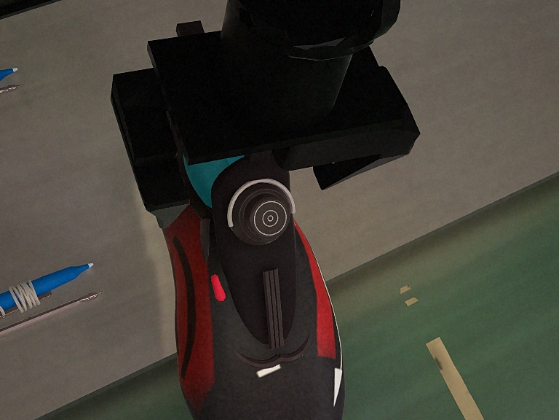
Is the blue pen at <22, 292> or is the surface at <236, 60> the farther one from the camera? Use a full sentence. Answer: From the camera's viewpoint, the farther of the blue pen at <22, 292> and the surface at <236, 60> is the blue pen at <22, 292>.
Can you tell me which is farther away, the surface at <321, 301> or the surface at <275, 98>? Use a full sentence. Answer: In terms of distance to the camera, between the surface at <321, 301> and the surface at <275, 98> the larger belongs to the surface at <321, 301>.
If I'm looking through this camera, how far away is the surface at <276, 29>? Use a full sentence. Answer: The camera is separated from the surface at <276, 29> by 394 mm.
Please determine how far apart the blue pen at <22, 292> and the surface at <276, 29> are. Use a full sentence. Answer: The distance of the blue pen at <22, 292> from the surface at <276, 29> is about 257 mm.
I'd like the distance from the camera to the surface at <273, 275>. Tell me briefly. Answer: The surface at <273, 275> sits 536 mm from the camera.
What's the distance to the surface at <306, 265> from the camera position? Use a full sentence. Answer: The distance from the camera to the surface at <306, 265> is 560 mm.
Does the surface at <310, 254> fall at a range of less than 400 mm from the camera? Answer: no
